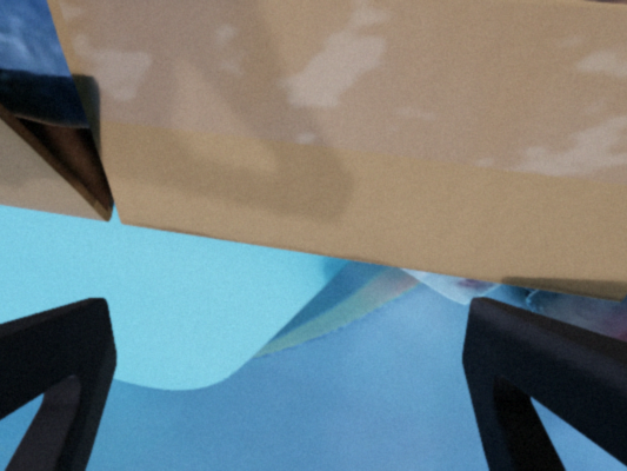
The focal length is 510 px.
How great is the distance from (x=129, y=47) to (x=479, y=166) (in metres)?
0.072

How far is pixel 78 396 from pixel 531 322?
68mm

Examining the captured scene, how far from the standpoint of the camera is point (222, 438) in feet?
1.001

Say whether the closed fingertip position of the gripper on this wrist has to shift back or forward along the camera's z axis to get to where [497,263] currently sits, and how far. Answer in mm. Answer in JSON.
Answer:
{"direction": "forward", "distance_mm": 23}

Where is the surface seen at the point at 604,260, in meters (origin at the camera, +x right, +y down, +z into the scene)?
(0.062, 0.005, 0.110)

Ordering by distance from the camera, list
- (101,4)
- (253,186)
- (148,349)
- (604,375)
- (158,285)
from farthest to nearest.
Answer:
1. (148,349)
2. (158,285)
3. (253,186)
4. (101,4)
5. (604,375)

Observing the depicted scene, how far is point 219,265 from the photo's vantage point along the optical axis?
18.3 cm

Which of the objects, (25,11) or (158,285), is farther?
(158,285)

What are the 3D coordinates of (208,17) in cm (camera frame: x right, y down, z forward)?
(-1.9, -3.9, 9.2)

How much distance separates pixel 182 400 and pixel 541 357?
10.88 inches

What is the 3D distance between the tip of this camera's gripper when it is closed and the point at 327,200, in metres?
0.034

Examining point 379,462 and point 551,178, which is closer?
point 551,178

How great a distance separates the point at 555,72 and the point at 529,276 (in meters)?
0.049

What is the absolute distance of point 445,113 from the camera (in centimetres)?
9.5

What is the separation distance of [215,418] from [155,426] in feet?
0.118

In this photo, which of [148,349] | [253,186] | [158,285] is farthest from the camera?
[148,349]

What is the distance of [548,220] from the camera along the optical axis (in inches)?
4.20

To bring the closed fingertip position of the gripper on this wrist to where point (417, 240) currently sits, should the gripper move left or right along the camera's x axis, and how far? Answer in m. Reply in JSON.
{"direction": "right", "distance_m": 0.028}

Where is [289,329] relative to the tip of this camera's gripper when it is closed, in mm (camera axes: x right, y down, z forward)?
(-13, 50, 274)

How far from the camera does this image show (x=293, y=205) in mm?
118

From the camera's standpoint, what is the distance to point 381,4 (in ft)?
0.278

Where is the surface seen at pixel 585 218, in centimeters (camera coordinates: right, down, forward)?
(5.5, -0.3, 10.4)

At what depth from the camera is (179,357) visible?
0.245 metres

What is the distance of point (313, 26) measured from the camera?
90 millimetres

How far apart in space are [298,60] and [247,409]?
0.270 m

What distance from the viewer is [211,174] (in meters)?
0.117

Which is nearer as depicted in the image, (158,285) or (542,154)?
(542,154)
